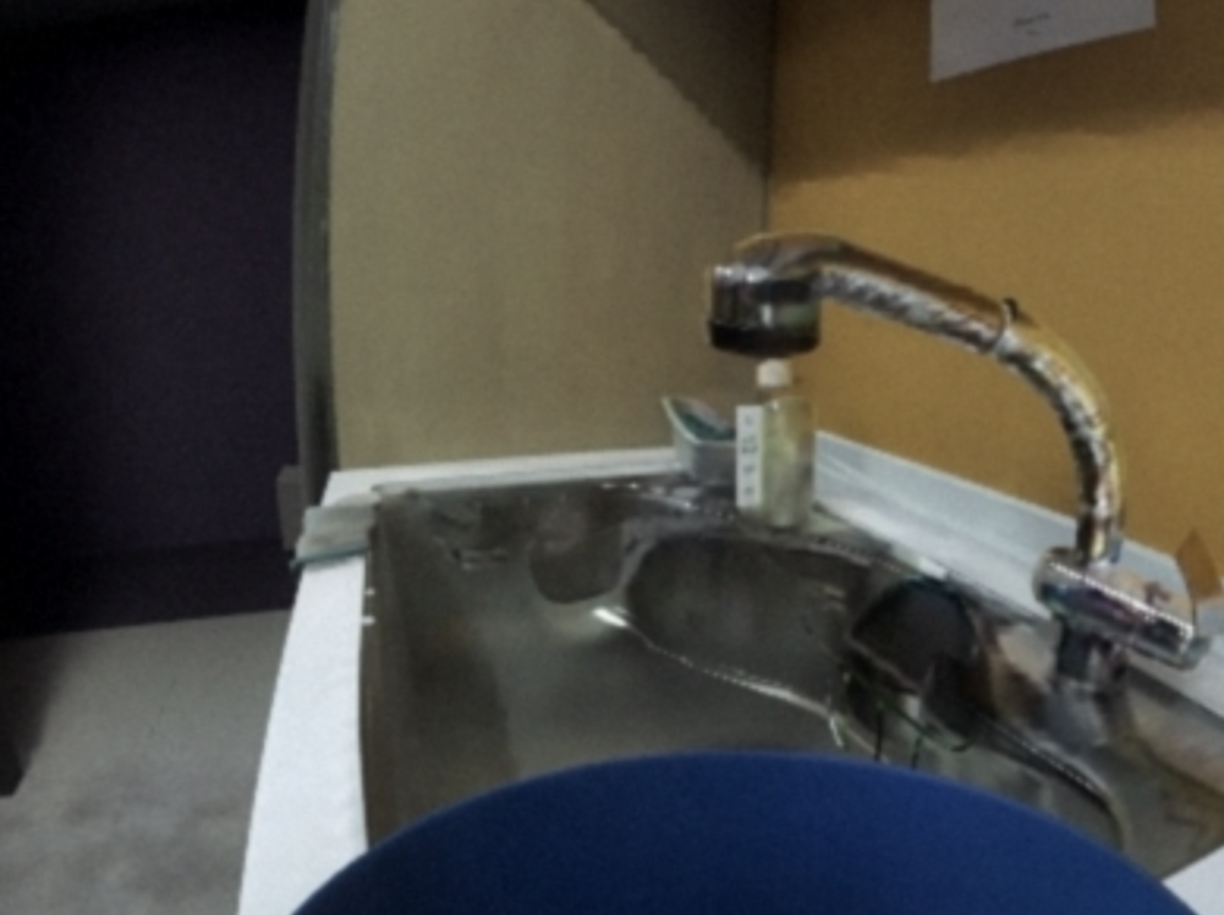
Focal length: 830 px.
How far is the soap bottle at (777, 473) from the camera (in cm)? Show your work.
True size ≈ 12.7 cm
Edge pixels: (777, 400), (777, 525)
Size in the image = 525 − 400 = 125 px
Distance = focal length × true size / size in the image = 830 × 12.7 / 125 = 84.3 cm
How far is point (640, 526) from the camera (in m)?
1.016
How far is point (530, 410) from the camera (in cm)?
108.1
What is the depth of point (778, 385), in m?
0.823
